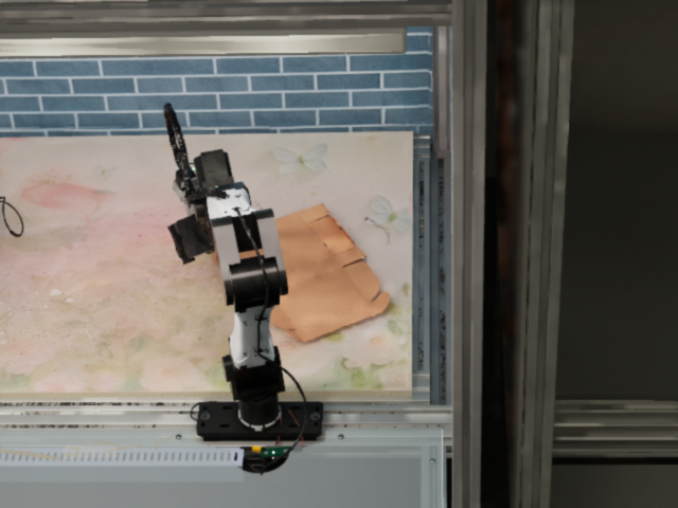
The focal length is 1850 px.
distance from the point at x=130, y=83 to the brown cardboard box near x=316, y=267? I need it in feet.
1.8 ft
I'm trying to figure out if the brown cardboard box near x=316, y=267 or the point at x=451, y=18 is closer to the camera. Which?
The point at x=451, y=18
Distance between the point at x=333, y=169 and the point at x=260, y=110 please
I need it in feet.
0.6 ft
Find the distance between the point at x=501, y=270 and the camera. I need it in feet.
10.6 ft
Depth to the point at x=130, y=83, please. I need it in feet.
11.5 ft
